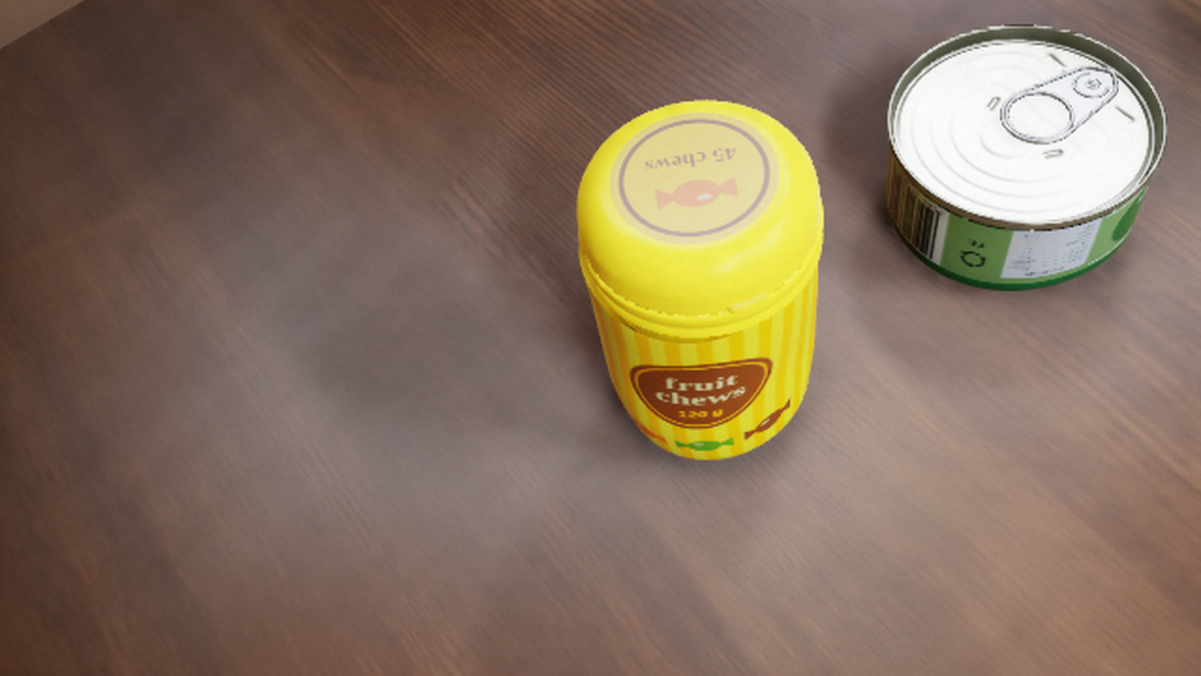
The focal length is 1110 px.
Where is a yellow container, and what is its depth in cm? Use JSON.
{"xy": [663, 261], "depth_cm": 23.3}
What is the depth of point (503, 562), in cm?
30.6
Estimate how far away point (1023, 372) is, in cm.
31.2
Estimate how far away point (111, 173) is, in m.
0.411
